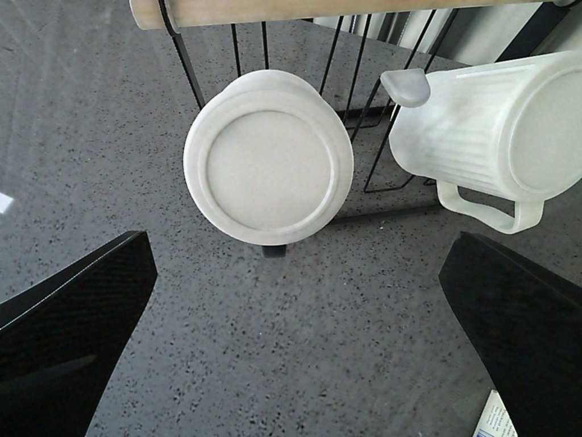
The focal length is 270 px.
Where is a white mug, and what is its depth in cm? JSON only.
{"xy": [244, 180], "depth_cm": 13.9}
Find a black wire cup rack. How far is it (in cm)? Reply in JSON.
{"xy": [150, 11], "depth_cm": 12.6}
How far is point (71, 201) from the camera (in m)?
0.277
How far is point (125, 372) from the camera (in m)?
0.226
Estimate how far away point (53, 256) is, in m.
0.257
